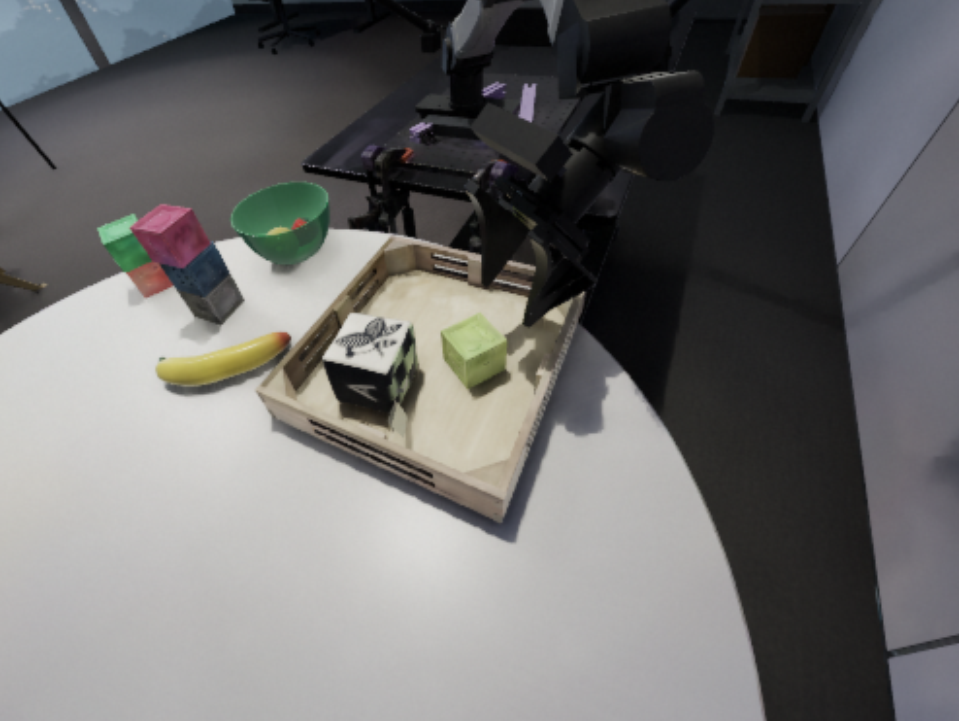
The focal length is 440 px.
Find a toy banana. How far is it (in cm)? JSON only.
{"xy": [212, 360], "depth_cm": 54.0}
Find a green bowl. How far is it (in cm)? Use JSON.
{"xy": [264, 205], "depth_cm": 73.9}
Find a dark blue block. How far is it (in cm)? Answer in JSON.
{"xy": [204, 274], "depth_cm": 59.1}
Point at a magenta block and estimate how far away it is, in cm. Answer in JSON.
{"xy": [181, 232], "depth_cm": 54.7}
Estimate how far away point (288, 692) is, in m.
0.341
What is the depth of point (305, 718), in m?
0.329
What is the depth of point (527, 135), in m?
0.337
